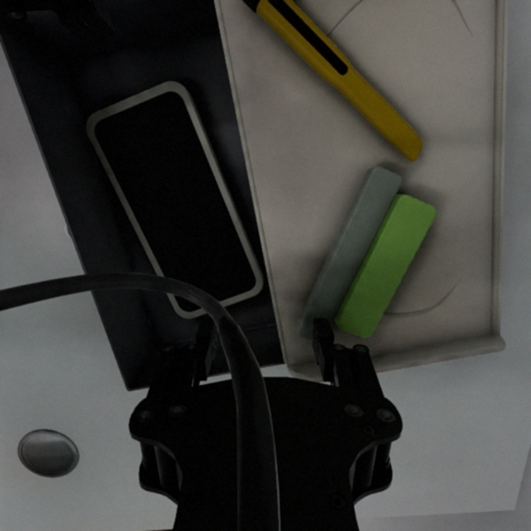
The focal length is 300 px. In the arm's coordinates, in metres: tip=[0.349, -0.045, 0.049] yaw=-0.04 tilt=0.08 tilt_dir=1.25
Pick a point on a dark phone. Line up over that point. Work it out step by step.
Dark phone: pixel (168, 129)
Spot straight below the gripper: (262, 285)
Offset right in the image ≈ -0.066 m
Offset up in the image ≈ 0.117 m
Image right, in the arm's axes = (cos(yaw), sin(yaw)) = (cos(-0.04), sin(-0.04)) = (0.999, -0.040)
Image up, in the arm's axes = (-sin(yaw), cos(yaw)) = (0.040, 0.999)
Move = offset right × image right + offset up × image up = -0.066 × (0.999, -0.040) + 0.117 × (0.040, 0.999) = (-0.061, 0.120) m
Goal = tip + move = (0.349, -0.045) + (-0.061, 0.120) = (0.288, 0.075) m
Length of the move = √((-0.061)² + 0.120²) = 0.135 m
Lined up already (within 0.02 m)? 0.135 ≥ 0.02, so no
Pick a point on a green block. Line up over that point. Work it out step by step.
Green block: pixel (367, 275)
Spot straight below the gripper: (262, 285)
Offset right in the image ≈ 0.055 m
Offset up in the image ≈ 0.035 m
Image right, in the arm's axes = (cos(yaw), sin(yaw)) = (cos(-0.04), sin(-0.04)) = (0.999, -0.040)
Image up, in the arm's axes = (-sin(yaw), cos(yaw)) = (0.040, 0.999)
Move = offset right × image right + offset up × image up = 0.055 × (0.999, -0.040) + 0.035 × (0.040, 0.999) = (0.056, 0.033) m
Goal = tip + move = (0.349, -0.045) + (0.056, 0.033) = (0.405, -0.012) m
Length of the move = √(0.056² + 0.033²) = 0.065 m
Lined up already (within 0.02 m)? 0.065 ≥ 0.02, so no
